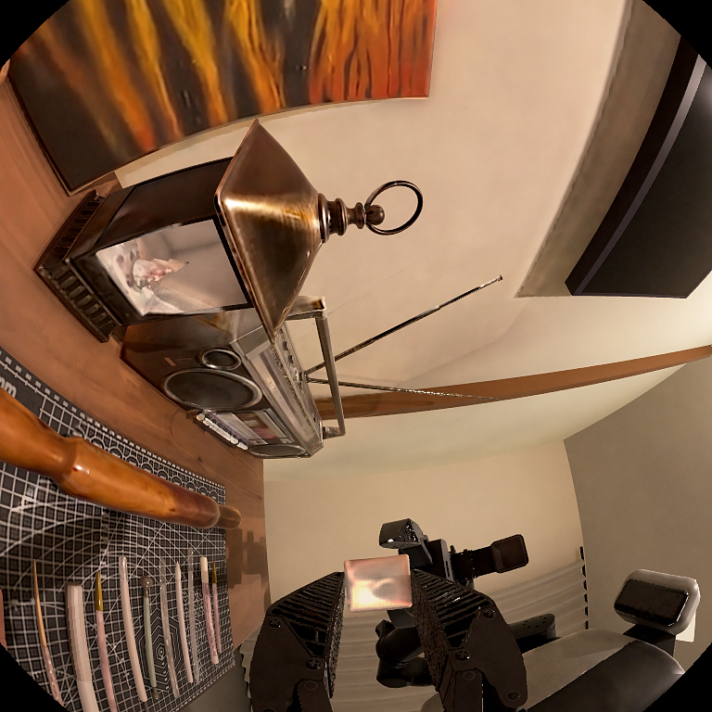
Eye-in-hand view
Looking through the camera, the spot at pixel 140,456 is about 24.5 cm away.
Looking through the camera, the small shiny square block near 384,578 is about 12.4 cm away.
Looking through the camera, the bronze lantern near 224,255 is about 23.8 cm away.
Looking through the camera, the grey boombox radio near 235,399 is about 33.1 cm away.
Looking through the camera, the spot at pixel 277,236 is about 16.0 cm away.
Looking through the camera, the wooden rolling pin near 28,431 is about 9.7 cm away.
